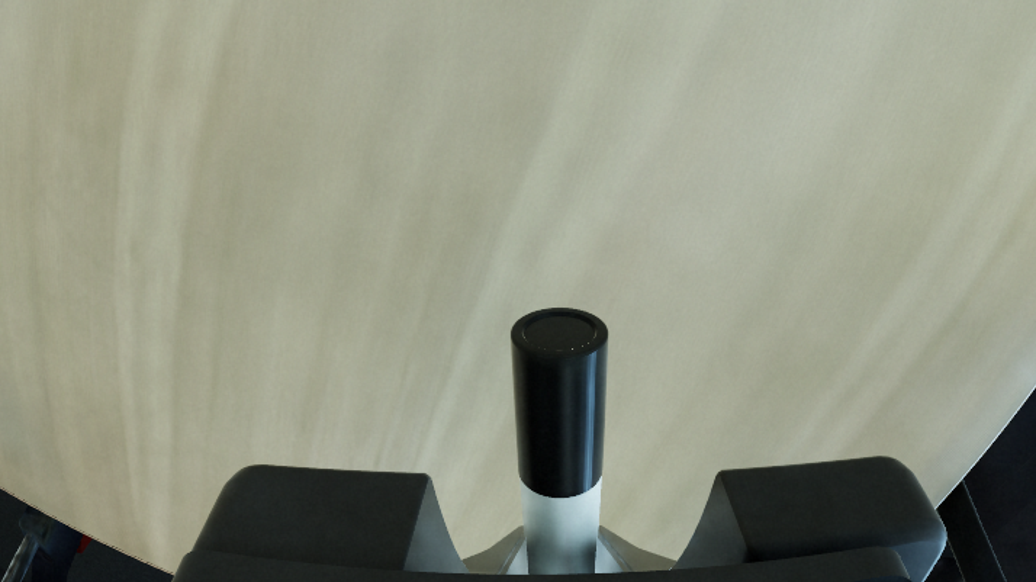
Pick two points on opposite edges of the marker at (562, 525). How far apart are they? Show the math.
True size ≈ 1.7 cm
Edges: (524, 526), (599, 525)
Size in pixels = √((599 - 524)² + (526 - 525)²) = 75 px
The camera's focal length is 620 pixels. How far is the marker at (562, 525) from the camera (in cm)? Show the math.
Depth = focal length × true size / size in pixels = 620 × 1.7 / 75 = 14.1 cm
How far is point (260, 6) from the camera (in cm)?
15.1
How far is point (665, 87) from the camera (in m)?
0.167
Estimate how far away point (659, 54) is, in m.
0.162
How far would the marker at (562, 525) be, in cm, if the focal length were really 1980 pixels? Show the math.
Depth = focal length × true size / size in pixels = 1980 × 1.7 / 75 = 44.9 cm
